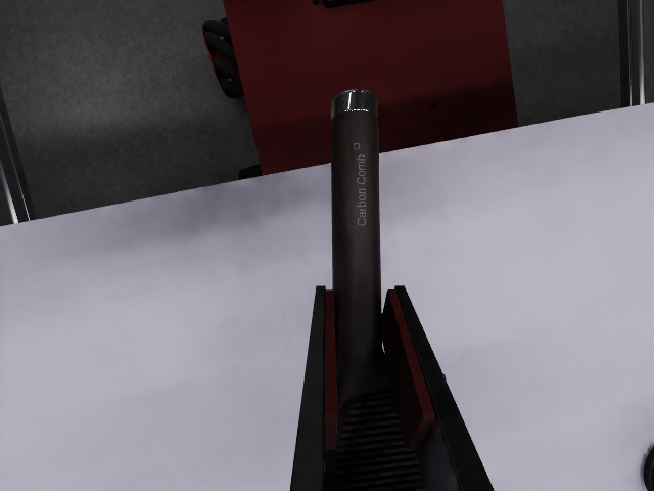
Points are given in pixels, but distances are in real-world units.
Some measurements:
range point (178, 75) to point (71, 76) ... 32.3 cm
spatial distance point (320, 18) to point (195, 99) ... 51.5 cm
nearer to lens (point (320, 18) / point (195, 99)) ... point (320, 18)
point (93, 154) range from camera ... 77.8 cm
